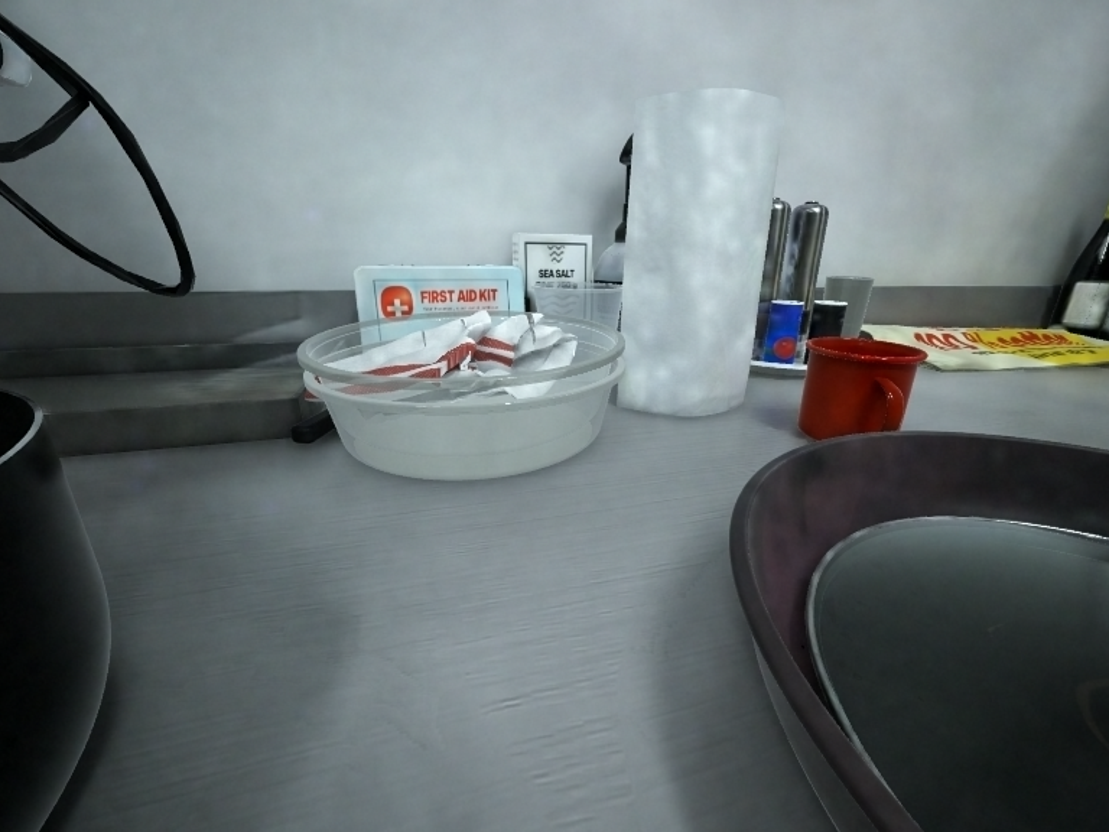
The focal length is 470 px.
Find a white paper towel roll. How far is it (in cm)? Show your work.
Pixel: (672, 210)
Opposite edges: (688, 415), (711, 88)
Apparent size = √((711 − 688)² + (415 − 88)²) = 328 px
Real size ≈ 27.5 cm
Distance from the camera = focal length × real size ÷ apparent size = 470 × 27.5 ÷ 328 = 39.4 cm
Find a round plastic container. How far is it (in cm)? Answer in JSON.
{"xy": [472, 431], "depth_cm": 30.6}
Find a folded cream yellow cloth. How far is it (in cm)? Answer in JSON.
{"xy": [1033, 345], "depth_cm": 78.9}
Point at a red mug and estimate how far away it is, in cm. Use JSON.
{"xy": [855, 383], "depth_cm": 37.7}
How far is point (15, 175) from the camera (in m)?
0.502
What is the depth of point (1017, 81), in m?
0.838
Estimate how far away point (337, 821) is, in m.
0.136
